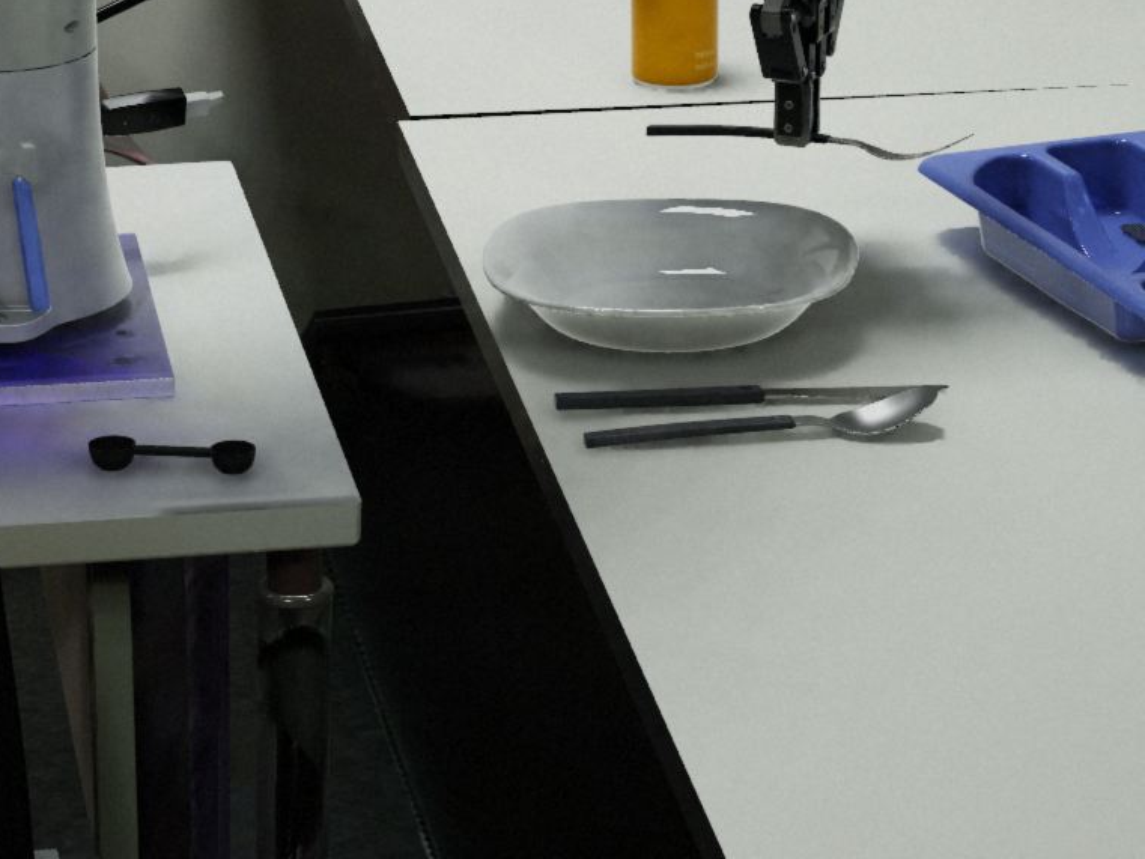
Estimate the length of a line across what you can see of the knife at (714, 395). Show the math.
Actual span ~ 21.8 cm
Endpoints: (553, 402), (947, 387)
Span in pixels = sqrt((947 - 553)**2 + (402 - 387)**2) = 394 px
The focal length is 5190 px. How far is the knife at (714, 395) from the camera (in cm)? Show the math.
Depth = focal length * actual span / span in pixels = 5190 * 21.8 / 394 = 287.2 cm
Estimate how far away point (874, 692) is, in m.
2.43
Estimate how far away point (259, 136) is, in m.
4.92
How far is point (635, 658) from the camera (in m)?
2.47
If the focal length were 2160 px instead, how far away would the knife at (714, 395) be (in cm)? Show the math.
Depth = focal length * actual span / span in pixels = 2160 * 21.8 / 394 = 119.5 cm
